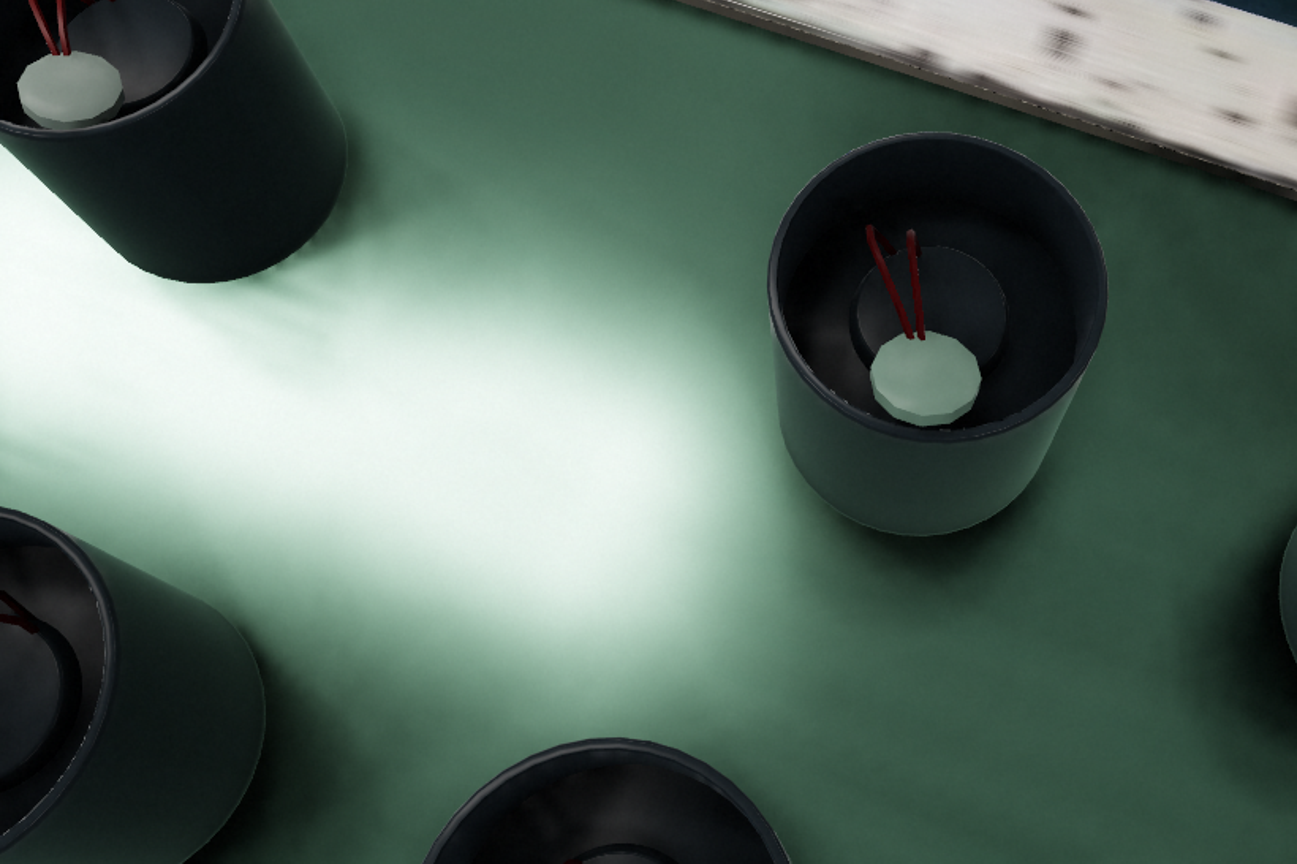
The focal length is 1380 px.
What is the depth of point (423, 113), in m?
0.35
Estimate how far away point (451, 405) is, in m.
0.32
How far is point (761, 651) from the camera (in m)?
0.30
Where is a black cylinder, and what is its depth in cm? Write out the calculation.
Pixel: (230, 143)
Opposite edges: (20, 162), (274, 8)
Size in pixels = sqrt((274 - 20)**2 + (162 - 8)**2) = 297 px
True size ~ 5.9 cm
Depth = focal length * true size / size in pixels = 1380 * 5.9 / 297 = 27.4 cm
